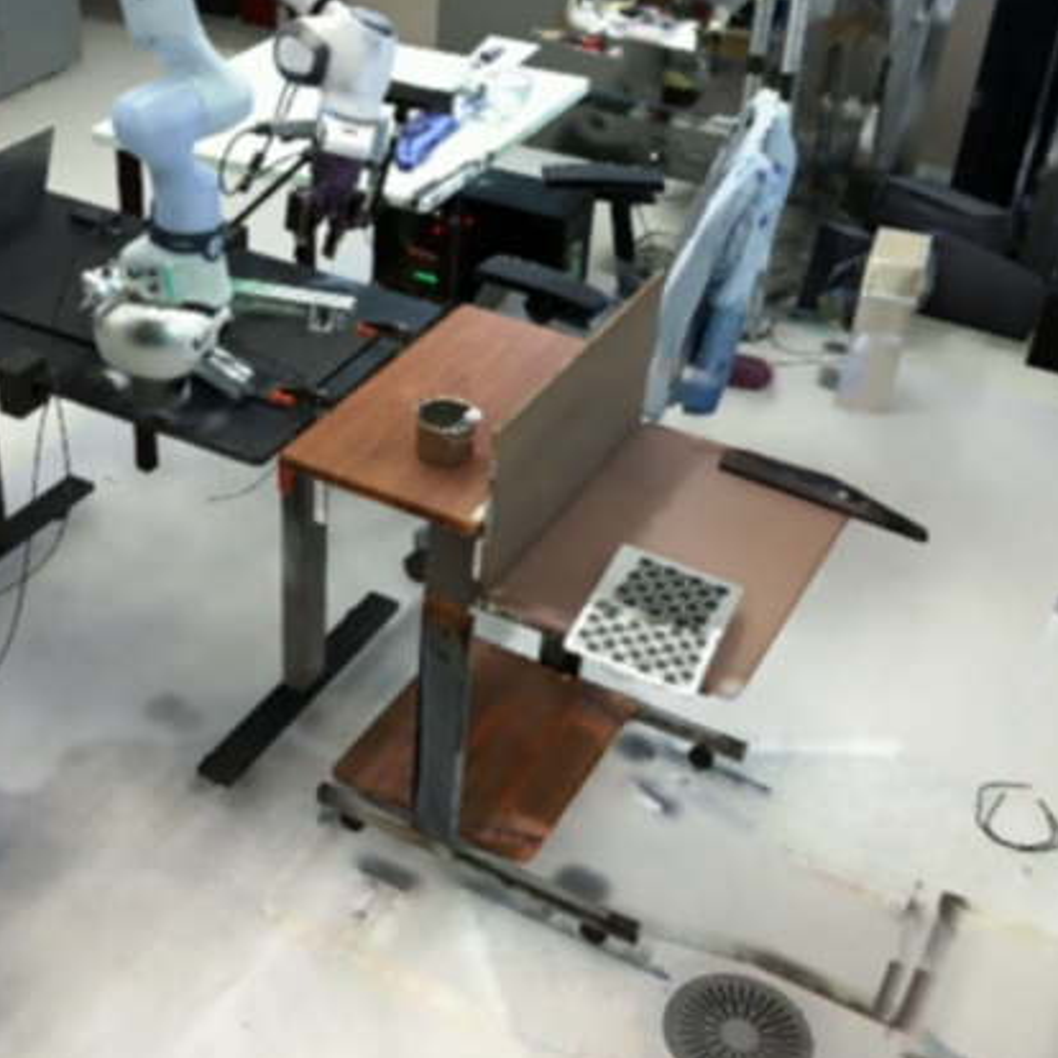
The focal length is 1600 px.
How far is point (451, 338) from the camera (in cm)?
276.3
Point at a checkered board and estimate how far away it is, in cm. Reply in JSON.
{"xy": [642, 596], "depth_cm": 232.0}
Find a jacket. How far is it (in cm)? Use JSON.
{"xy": [678, 313], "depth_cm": 301.9}
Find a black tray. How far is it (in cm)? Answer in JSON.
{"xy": [870, 512], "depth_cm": 257.0}
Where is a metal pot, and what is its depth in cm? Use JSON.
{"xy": [428, 451], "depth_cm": 241.6}
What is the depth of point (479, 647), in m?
3.154
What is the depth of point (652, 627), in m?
2.262
